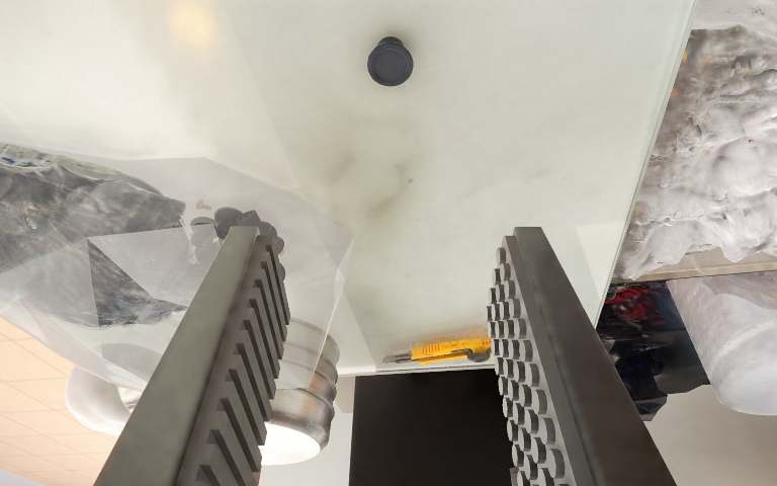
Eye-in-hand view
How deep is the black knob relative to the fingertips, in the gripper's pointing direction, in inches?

7.5 inches.

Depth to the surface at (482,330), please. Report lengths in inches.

19.1 inches.

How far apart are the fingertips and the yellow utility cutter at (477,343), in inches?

16.2 inches.

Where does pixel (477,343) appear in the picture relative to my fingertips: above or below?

Below.

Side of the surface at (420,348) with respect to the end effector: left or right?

Right.

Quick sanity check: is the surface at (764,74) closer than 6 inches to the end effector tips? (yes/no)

No.

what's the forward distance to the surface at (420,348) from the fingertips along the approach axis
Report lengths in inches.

9.4 inches.

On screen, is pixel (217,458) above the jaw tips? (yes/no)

No.

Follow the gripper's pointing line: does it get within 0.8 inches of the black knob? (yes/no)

No.

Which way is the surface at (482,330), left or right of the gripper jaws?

Right.

